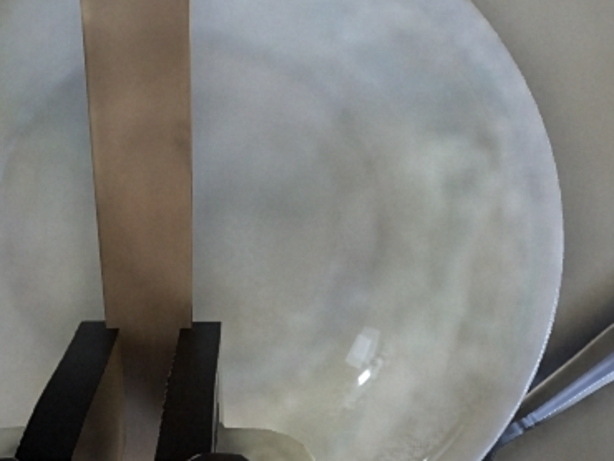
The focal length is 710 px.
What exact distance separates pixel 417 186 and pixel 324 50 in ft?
0.109

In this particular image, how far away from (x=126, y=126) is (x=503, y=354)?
8.1 centimetres

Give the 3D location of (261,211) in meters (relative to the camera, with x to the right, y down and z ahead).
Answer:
(-0.010, -0.004, 0.153)

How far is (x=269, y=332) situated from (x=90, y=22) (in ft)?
0.287

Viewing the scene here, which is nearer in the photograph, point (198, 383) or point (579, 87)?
point (198, 383)

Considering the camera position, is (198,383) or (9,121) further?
(9,121)

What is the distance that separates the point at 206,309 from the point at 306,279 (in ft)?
0.077

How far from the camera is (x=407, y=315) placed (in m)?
0.154

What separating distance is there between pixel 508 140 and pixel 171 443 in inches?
2.95

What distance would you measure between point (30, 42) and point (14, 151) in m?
0.025

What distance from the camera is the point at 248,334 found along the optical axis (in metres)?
0.163

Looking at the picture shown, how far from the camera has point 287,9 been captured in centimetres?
13.0

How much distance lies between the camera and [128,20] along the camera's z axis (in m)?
0.097

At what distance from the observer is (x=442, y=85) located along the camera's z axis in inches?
4.94

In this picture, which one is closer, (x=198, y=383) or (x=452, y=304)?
(x=198, y=383)

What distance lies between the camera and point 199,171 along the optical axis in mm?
149

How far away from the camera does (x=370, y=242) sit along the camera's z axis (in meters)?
0.157

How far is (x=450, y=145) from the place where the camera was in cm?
13.4

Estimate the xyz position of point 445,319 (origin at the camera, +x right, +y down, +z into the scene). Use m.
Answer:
(0.028, 0.018, 0.147)

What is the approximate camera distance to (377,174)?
0.151m

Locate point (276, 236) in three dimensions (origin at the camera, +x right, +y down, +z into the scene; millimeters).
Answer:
(-7, 1, 156)
